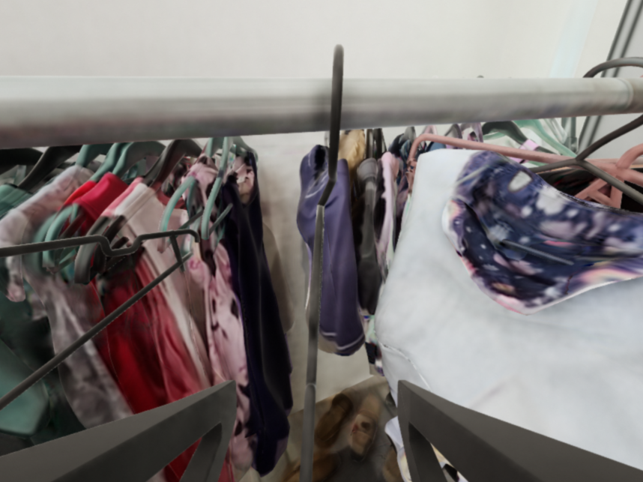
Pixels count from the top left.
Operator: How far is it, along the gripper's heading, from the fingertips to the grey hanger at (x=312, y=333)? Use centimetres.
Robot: 1.7 centimetres or so.
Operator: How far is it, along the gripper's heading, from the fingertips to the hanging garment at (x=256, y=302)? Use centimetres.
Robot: 38.4 centimetres or so.
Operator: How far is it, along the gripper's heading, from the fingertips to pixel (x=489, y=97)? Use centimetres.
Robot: 5.2 centimetres or so.
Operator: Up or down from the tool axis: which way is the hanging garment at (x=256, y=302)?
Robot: Go down.
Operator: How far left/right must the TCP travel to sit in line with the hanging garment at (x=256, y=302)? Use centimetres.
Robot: 11.8 centimetres to the left, more or less.
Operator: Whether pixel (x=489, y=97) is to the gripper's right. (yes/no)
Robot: Yes
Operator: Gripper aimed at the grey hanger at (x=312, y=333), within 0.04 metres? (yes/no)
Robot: Yes
